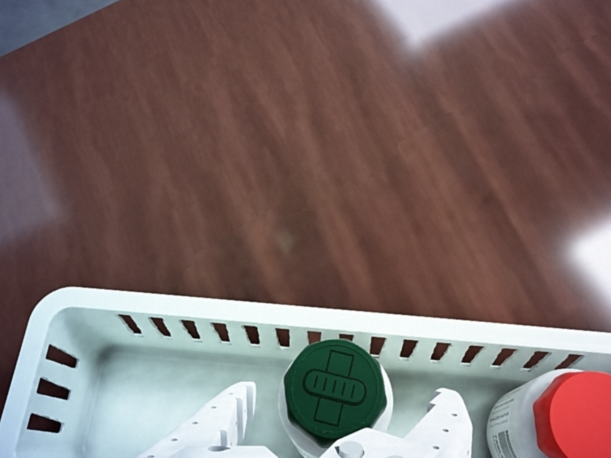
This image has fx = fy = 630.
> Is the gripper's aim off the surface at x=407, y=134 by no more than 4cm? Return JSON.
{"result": false}
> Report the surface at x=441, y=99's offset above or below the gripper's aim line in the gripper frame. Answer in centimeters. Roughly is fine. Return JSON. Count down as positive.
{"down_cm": -9}
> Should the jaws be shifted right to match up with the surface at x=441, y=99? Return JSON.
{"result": true}
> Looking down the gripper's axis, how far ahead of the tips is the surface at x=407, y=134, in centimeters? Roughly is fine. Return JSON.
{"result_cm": 18}
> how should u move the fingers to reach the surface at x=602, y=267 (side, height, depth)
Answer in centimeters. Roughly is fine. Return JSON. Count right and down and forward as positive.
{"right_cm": 15, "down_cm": 0, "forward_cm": 13}
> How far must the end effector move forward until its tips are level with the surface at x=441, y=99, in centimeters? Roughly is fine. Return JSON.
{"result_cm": 19}
